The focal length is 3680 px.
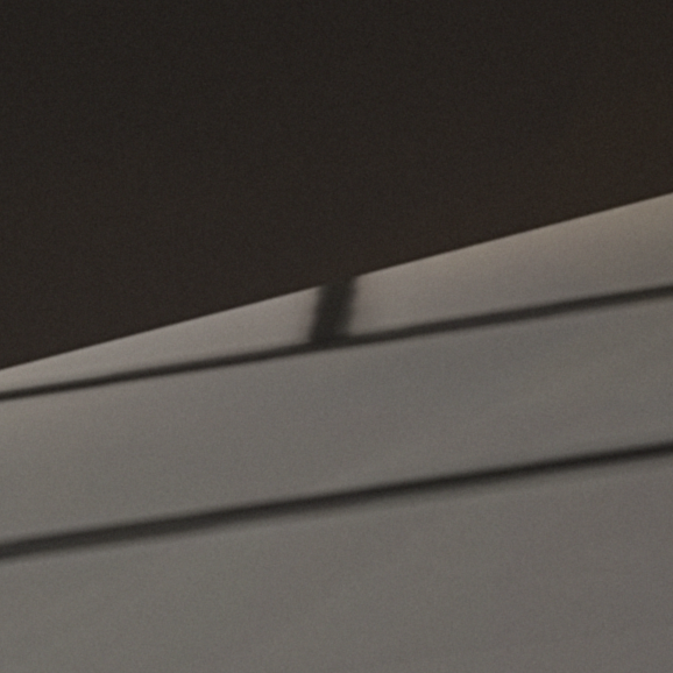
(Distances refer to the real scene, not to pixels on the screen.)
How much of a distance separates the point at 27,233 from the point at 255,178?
32 millimetres

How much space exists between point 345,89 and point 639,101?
0.044m

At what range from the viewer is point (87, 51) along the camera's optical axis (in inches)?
18.96

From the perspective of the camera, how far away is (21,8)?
1.565 feet

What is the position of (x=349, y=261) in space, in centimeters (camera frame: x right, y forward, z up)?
(0.2, 50.2, 1.0)

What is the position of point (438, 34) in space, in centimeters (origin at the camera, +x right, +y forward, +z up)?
(1.4, 50.0, 4.1)

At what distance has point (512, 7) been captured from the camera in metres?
0.503

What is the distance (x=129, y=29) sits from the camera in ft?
1.585

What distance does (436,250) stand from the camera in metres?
0.507

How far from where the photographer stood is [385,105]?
0.499 m

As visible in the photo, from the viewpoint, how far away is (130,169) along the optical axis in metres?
0.488

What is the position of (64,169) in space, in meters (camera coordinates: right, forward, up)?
(-0.036, 0.484, 0.022)

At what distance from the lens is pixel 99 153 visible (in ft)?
1.592

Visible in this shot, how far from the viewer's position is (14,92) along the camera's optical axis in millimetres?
479
